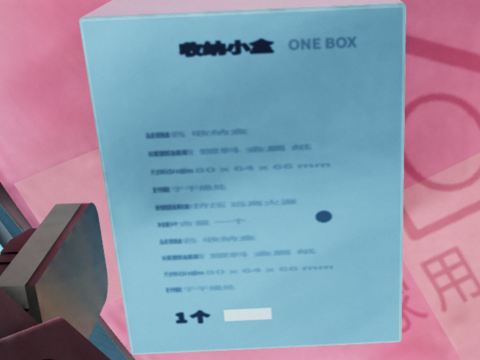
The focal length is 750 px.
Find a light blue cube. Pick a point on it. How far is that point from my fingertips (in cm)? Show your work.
Where the fingertips would meet: pixel (310, 227), depth ≈ 15.8 cm
Light blue cube: pixel (284, 211), depth ≈ 17.9 cm
Ahead = object depth - fingertip depth = 17.9 - 15.8 = 2.1 cm
Right of the fingertips ≈ -0.6 cm
Down from the fingertips ≈ -0.4 cm
Straight-line distance = √(ahead² + right² + down²) = √(2.1² + (-0.6)² + (-0.4)²) = 2.2 cm
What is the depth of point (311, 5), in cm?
16.3
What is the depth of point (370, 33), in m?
0.162
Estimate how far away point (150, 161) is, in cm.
17.3
